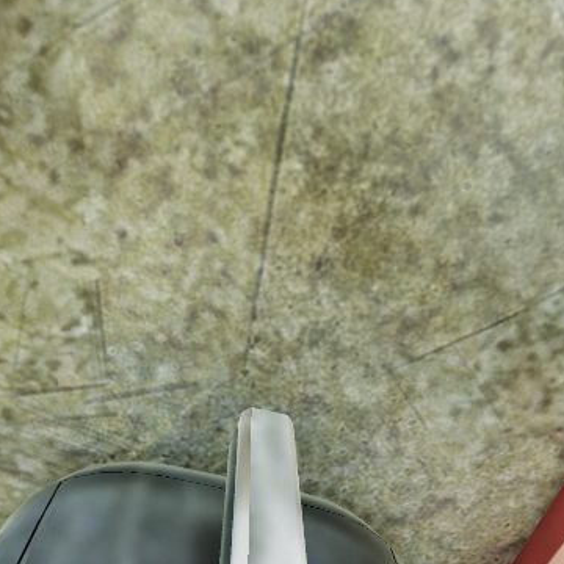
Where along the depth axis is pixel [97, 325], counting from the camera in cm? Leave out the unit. 27.5
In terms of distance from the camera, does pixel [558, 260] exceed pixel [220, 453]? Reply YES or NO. NO
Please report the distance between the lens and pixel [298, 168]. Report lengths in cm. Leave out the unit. 24.6
